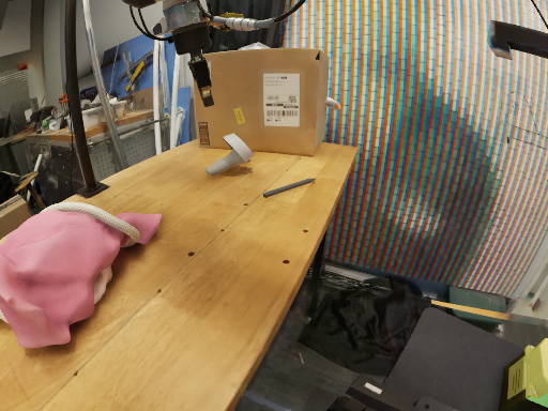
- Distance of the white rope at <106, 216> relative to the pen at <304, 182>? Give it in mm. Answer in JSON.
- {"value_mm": 387}
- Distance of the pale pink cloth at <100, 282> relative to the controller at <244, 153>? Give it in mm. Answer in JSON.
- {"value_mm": 398}
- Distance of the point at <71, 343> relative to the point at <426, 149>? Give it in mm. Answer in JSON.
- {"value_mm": 1227}
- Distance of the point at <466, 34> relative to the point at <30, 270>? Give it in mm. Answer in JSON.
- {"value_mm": 1348}
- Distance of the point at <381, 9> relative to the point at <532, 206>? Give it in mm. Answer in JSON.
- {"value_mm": 1120}
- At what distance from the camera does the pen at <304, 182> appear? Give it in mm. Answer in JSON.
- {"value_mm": 539}
